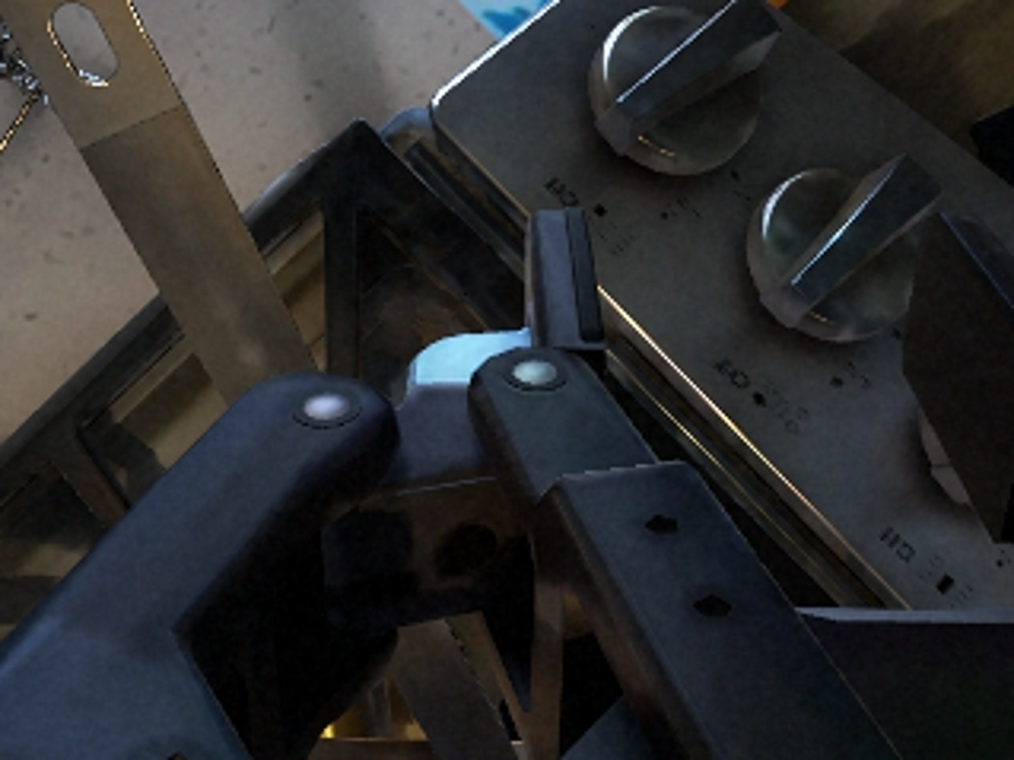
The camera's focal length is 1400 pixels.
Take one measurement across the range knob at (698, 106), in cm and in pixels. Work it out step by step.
True size ≈ 4.9 cm
Edge pixels: (677, 13), (713, 167)
Size in the image = √((713 − 677)² + (167 − 13)²) = 158 px
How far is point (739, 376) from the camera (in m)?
0.406
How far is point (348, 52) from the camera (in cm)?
45.1
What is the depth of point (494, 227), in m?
0.428
